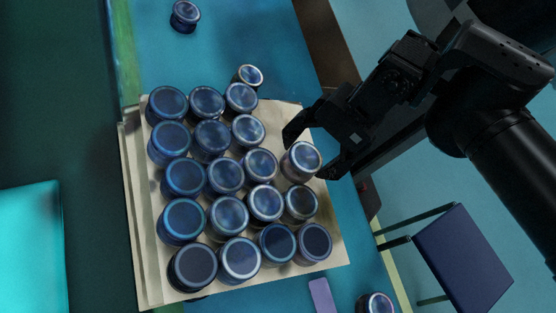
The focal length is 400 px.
Between the dark spool-shaped cylinder @ <198, 266> and the stool @ <465, 256>, the object deeper in the scene is the stool.
The depth of point <6, 220> is 0.567 metres.
The distance between the lens and point <536, 147> is 0.376 metres.
Of point <166, 14> and point <484, 239>, the camera is farther from point <484, 239>.
The real-world distance between the dark spool-shaped cylinder @ <198, 266> and the stool @ <465, 256> is approximately 1.009 metres.
From where the picture was taken, point <487, 46> is about 0.388 metres away.
The vector from point <6, 220> to point <166, 14> has a length of 0.527 metres.
Of the pair point <339, 197> and point <169, 200>, the one farther out is point <339, 197>.
